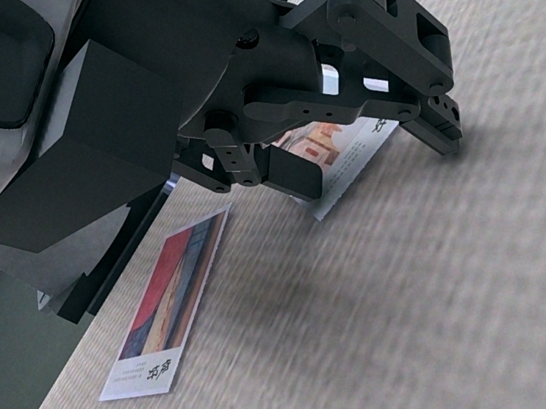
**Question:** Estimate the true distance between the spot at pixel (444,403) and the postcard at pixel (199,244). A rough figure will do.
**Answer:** 0.23 m

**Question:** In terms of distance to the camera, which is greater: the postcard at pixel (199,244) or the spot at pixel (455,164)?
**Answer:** the postcard at pixel (199,244)

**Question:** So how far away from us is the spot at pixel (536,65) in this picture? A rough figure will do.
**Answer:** 0.22 m

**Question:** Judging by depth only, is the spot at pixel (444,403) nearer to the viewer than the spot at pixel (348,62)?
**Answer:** yes

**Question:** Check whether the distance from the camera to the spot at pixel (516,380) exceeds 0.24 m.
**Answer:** no

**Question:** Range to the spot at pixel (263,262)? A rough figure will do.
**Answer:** 0.30 m

